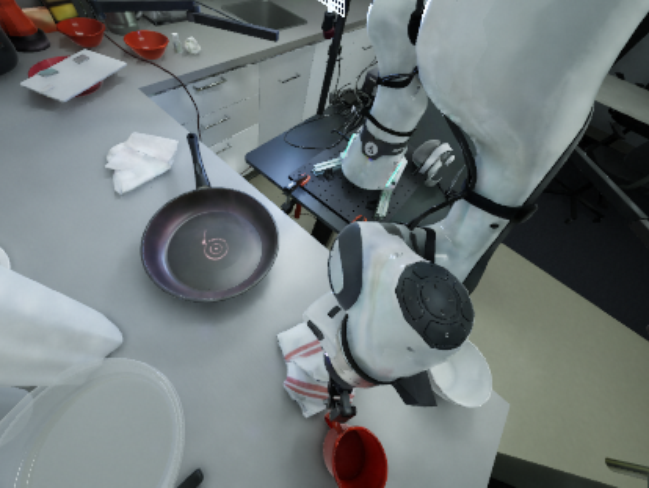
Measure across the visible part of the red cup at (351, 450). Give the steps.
Physical span ≈ 10.0 cm
Edge pixels: (323, 450), (383, 450)
Apparent span = 383 − 323 = 60 px
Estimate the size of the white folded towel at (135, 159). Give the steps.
Physical span ≈ 18.5 cm
Edge pixels: (114, 172), (171, 139)
Apparent span = √((171 − 114)² + (172 − 139)²) = 66 px
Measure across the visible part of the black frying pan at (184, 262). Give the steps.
Physical span ≈ 30.2 cm
Edge pixels: (150, 278), (241, 191)
Apparent span = √((241 − 150)² + (278 − 191)²) = 126 px
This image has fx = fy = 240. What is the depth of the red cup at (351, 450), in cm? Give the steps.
Depth = focal length × physical span ÷ apparent span = 240 × 10.0 ÷ 60 = 40.0 cm
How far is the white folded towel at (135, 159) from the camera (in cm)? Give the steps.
Depth = focal length × physical span ÷ apparent span = 240 × 18.5 ÷ 66 = 67.3 cm
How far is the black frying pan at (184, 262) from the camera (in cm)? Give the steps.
Depth = focal length × physical span ÷ apparent span = 240 × 30.2 ÷ 126 = 57.5 cm
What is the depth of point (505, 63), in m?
0.132
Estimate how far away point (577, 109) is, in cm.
15.4
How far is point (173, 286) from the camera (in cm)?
53.9
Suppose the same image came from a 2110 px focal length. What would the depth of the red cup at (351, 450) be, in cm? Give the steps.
Depth = focal length × physical span ÷ apparent span = 2110 × 10.0 ÷ 60 = 351.7 cm
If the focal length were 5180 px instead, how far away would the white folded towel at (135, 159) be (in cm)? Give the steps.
Depth = focal length × physical span ÷ apparent span = 5180 × 18.5 ÷ 66 = 1452.0 cm
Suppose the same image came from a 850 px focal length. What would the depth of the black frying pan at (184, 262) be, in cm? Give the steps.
Depth = focal length × physical span ÷ apparent span = 850 × 30.2 ÷ 126 = 203.7 cm
